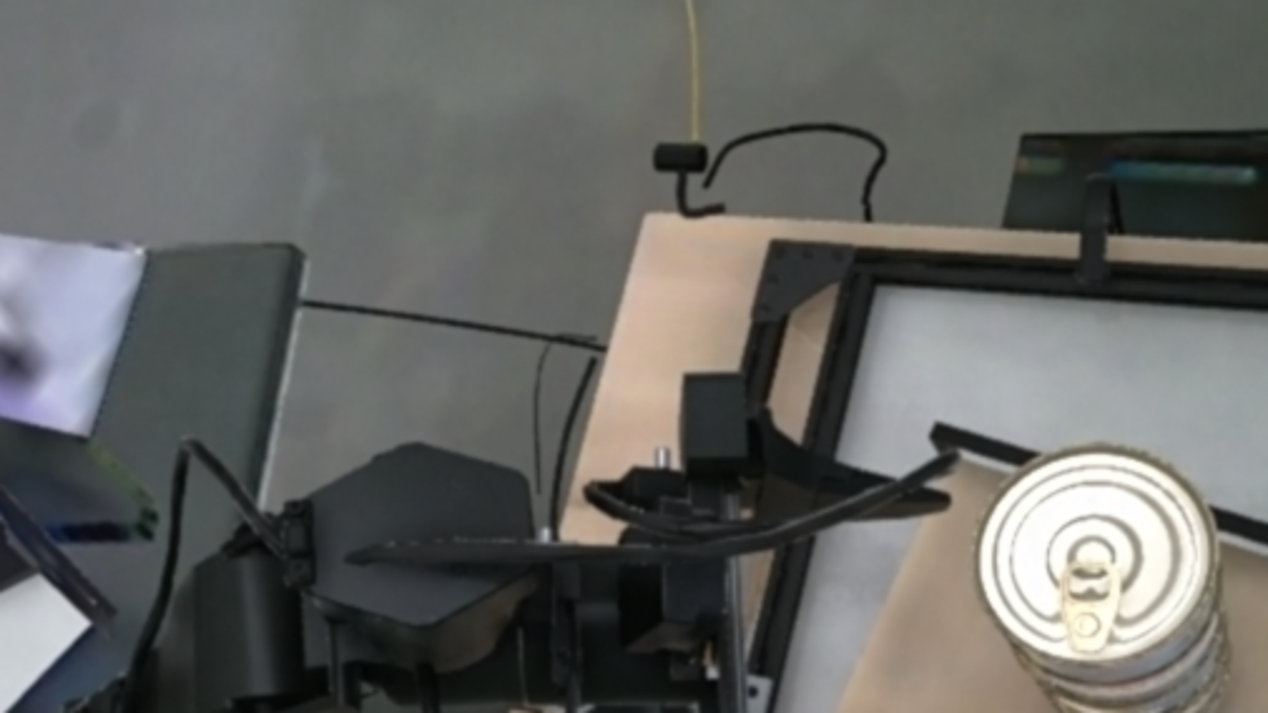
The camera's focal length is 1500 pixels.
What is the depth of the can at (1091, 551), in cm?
54.7
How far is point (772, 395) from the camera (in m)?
1.018
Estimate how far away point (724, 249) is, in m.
1.064
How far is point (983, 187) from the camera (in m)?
1.847
